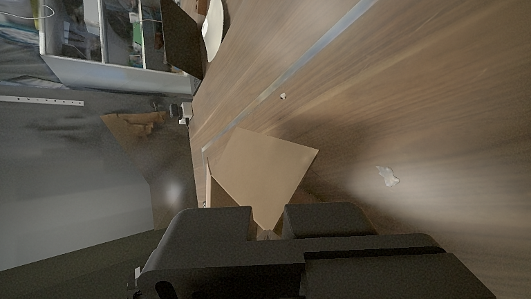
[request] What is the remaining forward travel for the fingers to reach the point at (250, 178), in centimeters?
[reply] Estimated 11.8 centimeters.
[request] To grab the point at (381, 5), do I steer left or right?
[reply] right
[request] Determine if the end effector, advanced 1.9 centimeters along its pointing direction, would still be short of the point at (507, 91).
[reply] Yep
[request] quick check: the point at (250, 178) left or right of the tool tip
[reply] Left, that's it.
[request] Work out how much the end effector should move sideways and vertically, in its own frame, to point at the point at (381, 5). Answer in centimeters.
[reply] Move 14.0 centimeters right and 18.6 centimeters up.
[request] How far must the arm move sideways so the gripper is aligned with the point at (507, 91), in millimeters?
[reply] Maybe 195 millimeters right.
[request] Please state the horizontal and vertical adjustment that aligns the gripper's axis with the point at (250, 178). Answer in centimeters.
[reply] You'd move 2.0 centimeters left and 2.7 centimeters down.
